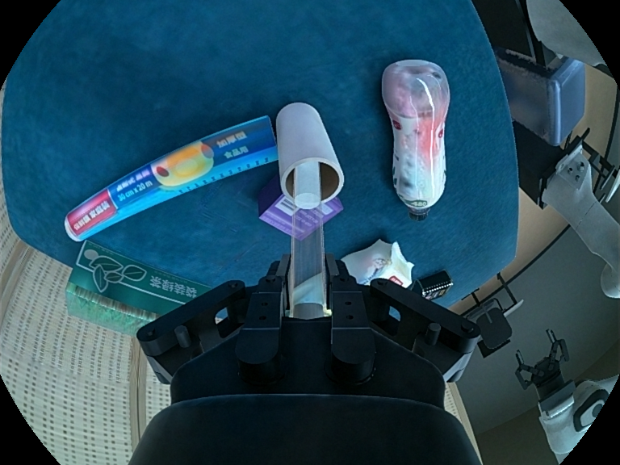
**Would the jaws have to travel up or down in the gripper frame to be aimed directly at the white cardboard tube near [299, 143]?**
up

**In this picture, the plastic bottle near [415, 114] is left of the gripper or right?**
right

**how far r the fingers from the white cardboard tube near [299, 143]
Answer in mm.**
89

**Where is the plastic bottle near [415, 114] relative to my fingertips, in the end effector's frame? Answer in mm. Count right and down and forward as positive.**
[96, -120, 59]

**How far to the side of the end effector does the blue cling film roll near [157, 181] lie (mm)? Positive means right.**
-145

